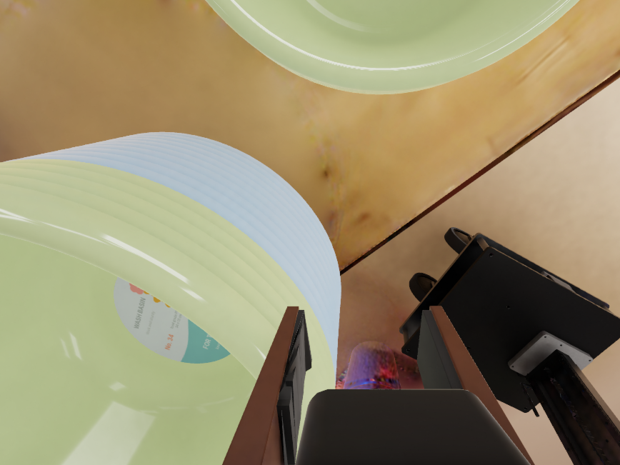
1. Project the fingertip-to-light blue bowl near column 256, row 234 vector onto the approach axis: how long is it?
87mm.
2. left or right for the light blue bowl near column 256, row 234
Left.
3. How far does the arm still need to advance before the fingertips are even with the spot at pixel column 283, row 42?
153mm.
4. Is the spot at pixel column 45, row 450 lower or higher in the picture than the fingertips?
Lower.
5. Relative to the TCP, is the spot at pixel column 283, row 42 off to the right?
No.
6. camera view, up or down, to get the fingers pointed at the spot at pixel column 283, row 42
Up.
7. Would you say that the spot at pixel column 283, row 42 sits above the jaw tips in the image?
Yes.
